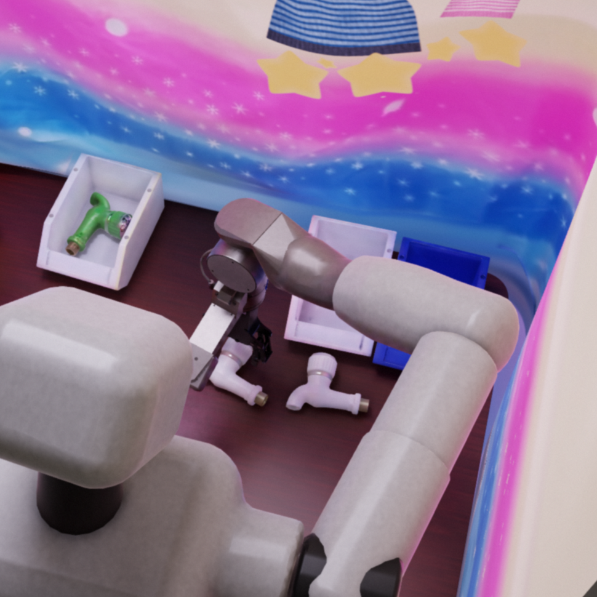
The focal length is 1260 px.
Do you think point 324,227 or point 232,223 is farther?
point 324,227

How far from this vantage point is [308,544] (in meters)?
1.092

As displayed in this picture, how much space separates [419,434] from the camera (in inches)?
45.18

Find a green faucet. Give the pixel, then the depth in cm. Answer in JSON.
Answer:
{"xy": [92, 223], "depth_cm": 181.1}

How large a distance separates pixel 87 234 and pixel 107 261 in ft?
0.154

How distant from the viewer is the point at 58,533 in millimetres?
1054

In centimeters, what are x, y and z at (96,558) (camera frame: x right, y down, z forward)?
(-16.7, 21.5, 104.5)

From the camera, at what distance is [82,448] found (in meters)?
0.898

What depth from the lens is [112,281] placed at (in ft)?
5.726

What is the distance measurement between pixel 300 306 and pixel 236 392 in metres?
0.160

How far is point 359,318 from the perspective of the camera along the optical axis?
4.279 ft

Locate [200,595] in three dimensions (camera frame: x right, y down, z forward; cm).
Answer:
(-8.2, 24.7, 105.2)

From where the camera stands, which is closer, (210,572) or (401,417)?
(210,572)

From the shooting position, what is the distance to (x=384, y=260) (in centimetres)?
131.5

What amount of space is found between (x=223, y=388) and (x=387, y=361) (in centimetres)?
22.4

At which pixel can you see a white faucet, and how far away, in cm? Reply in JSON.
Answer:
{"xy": [322, 397], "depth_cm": 167.8}

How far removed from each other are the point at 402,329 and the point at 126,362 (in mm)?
430

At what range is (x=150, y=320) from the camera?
0.974m

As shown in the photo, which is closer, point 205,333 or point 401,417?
point 401,417
